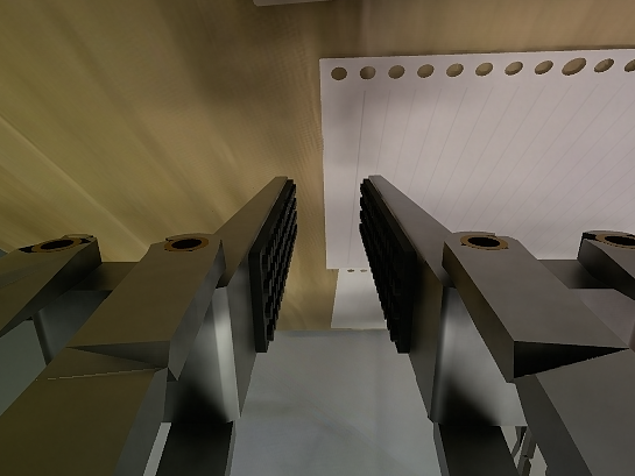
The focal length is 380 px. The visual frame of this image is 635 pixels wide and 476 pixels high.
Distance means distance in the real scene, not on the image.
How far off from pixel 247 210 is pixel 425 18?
0.079 m

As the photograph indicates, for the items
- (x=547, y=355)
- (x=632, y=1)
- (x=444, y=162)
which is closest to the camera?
(x=547, y=355)

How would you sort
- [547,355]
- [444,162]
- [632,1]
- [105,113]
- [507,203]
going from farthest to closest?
1. [507,203]
2. [444,162]
3. [105,113]
4. [632,1]
5. [547,355]

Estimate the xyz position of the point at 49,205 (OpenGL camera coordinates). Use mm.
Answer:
(-147, 18, -204)

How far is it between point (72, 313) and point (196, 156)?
127 mm

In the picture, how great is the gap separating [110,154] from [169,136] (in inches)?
1.28

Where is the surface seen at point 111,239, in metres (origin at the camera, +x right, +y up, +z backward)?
(-0.132, -0.001, -0.240)

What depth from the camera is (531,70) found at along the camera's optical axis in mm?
124

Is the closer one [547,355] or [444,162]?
[547,355]

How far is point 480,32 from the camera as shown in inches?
4.50

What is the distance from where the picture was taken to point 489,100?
135mm

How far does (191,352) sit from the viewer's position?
0.170 ft

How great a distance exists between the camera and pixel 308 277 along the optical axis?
11.76 inches

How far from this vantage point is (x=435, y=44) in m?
0.118

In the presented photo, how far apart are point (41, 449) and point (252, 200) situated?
7.9 centimetres

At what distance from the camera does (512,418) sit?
5.4 centimetres

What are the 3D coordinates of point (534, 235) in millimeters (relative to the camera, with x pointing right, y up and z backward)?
(131, 1, -228)

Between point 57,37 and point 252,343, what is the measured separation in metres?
0.118

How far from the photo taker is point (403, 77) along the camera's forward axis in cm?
12.6

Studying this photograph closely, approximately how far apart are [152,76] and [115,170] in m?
0.065

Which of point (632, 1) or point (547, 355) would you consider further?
point (632, 1)

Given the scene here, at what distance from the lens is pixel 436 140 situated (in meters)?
0.154
